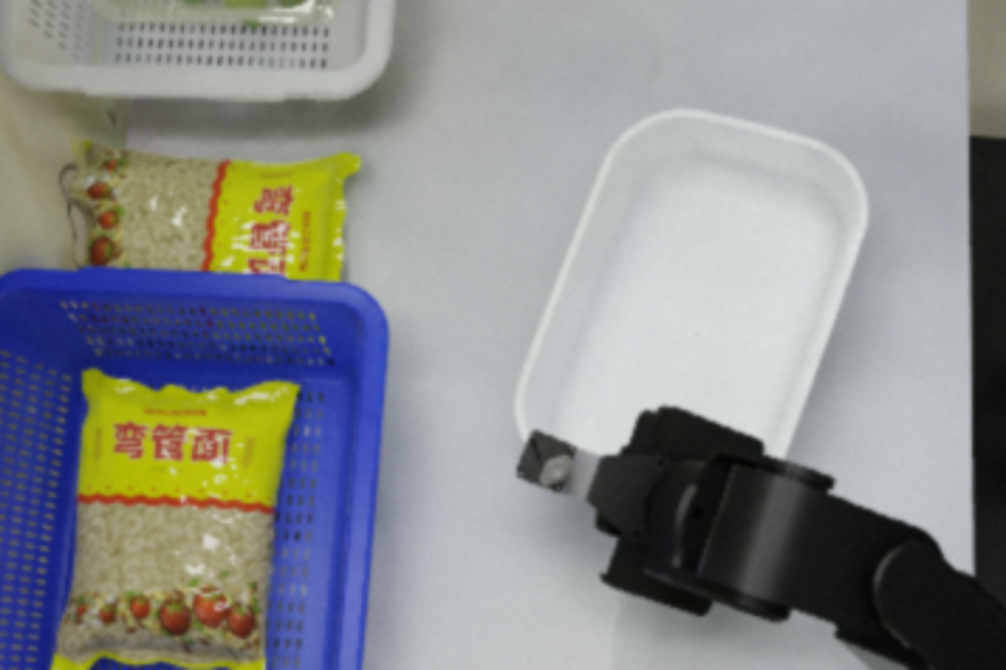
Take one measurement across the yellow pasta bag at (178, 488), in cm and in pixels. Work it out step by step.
Real span ≈ 18.1 cm
Opposite edges: (159, 660), (189, 393)
Apparent span = √((189 − 159)² + (660 − 393)²) = 269 px
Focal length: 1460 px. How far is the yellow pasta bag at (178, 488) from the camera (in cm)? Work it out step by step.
Distance = focal length × real span / apparent span = 1460 × 18.1 / 269 = 98.2 cm
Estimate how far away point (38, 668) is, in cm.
98.3
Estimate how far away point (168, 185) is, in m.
1.002
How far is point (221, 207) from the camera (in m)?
0.993
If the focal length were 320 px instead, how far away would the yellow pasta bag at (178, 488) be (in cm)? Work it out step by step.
Distance = focal length × real span / apparent span = 320 × 18.1 / 269 = 21.5 cm
